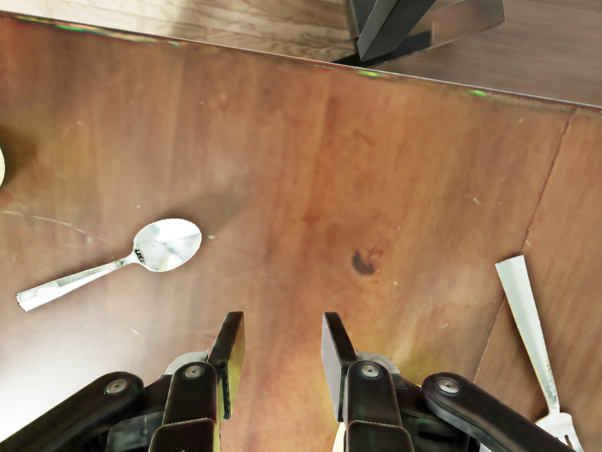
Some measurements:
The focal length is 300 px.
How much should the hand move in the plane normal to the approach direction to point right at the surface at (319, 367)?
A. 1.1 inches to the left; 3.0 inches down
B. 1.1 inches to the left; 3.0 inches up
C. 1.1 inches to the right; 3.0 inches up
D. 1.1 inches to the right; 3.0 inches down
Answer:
D
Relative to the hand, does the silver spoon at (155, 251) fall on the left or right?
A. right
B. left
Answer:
B
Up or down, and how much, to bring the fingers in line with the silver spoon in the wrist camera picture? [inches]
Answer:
0.5 inches up
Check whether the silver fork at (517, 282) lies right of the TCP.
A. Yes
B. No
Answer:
A
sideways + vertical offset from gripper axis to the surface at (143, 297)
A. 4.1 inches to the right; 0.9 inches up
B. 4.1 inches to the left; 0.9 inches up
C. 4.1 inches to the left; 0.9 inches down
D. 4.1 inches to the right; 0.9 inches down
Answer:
C
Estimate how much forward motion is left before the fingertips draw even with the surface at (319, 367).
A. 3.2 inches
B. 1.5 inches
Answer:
A
